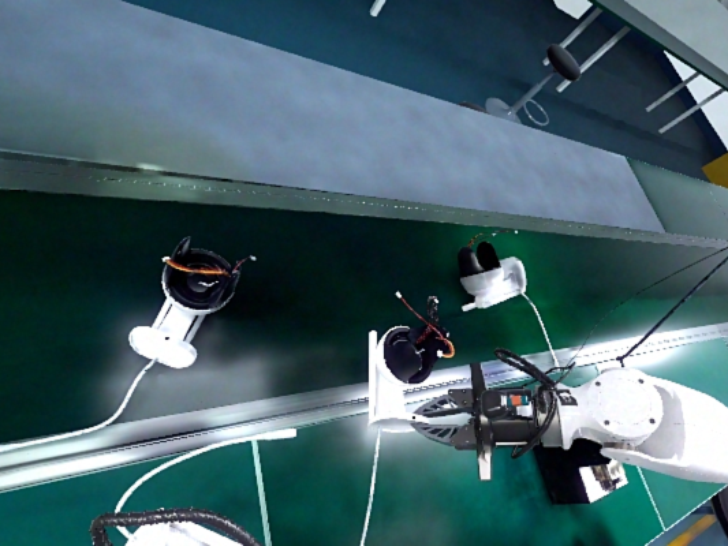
Which is farther out, point 316,123 or the white holder at pixel 380,395?
(1) point 316,123 (2) the white holder at pixel 380,395
(1)
Which sits closer to the camera, point 525,235 or point 691,393, in this frame?
(1) point 691,393 (2) point 525,235
(1)
From where this photo was taken, how far away is point 77,530?
(1) 83.2 centimeters (2) 14.5 centimeters (3) 26.0 centimeters (4) 46.5 centimeters
(4)
